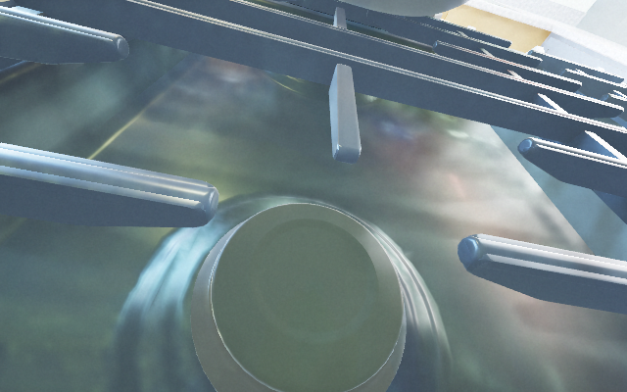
How far off is the burner cap at column 269, row 313 from the spot at pixel column 326, row 235? A rough figure will do.
0.03 m
How far does the spot at pixel column 318, row 242 lie from the point of view of this shot? A rough figure will do.
0.08 m
How much farther off is the spot at pixel column 504, row 88 than the burner cap at column 269, row 313? A rough figure will do.
0.11 m
I want to know how far the spot at pixel column 308, row 54 is from the camera. A rough figure will do.
0.12 m
